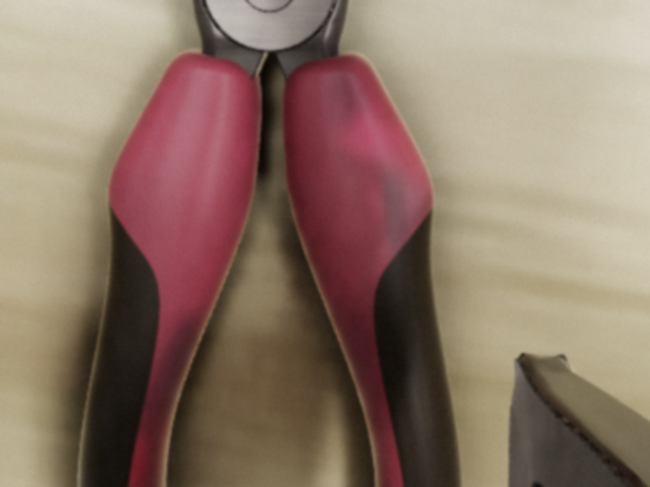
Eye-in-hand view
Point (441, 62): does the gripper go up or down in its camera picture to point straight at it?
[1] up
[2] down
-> [1] up
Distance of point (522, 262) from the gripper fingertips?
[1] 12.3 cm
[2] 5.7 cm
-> [2] 5.7 cm
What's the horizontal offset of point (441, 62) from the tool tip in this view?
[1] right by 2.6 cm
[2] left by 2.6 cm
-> [1] right by 2.6 cm
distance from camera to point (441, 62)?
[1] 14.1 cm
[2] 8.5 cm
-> [1] 14.1 cm
